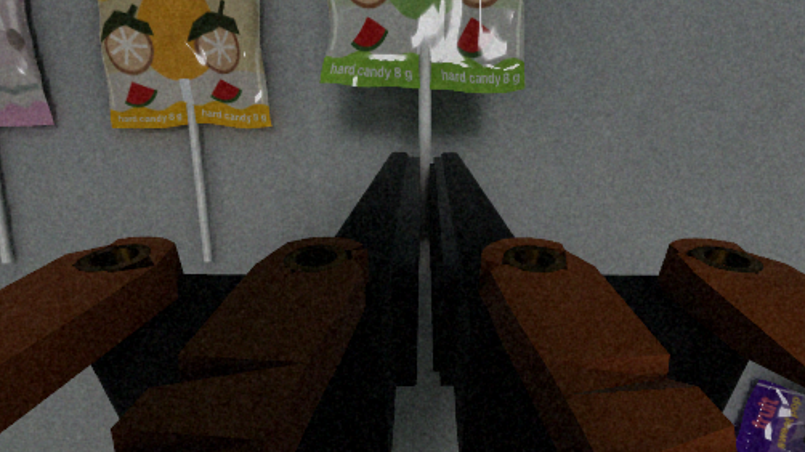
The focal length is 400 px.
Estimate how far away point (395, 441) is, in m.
0.166
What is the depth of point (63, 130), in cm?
14.8
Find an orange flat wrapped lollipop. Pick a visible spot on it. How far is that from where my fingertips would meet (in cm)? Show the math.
Where the fingertips would meet: at (424, 194), depth ≈ 10.7 cm
Orange flat wrapped lollipop: at (172, 18), depth ≈ 13.7 cm
Ahead = object depth - fingertip depth = 13.7 - 10.7 = 3.0 cm
Right of the fingertips ≈ -8.6 cm
Down from the fingertips ≈ -6.7 cm
Total distance = √(ahead² + right² + down²) = √(3.0² + (-8.6)² + (-6.7)²) = 11.3 cm
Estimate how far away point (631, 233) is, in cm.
15.7
